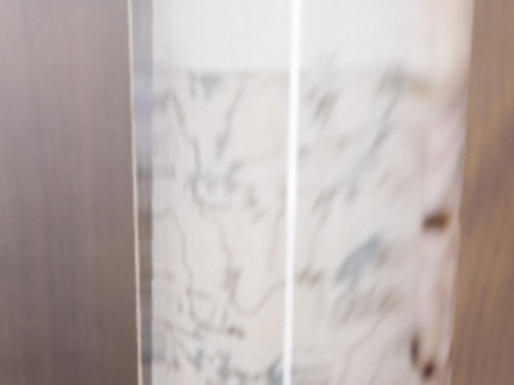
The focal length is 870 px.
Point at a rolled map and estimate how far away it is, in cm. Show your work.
Pixel: (279, 282)
Opposite edges: (134, 241), (459, 241)
Size in the image = 459 − 134 = 325 px
Real size ≈ 6.0 cm
Depth = focal length × real size / size in the image = 870 × 6.0 / 325 = 16.1 cm
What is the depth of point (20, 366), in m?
0.310
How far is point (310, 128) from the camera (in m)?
0.144
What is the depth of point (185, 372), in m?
0.162
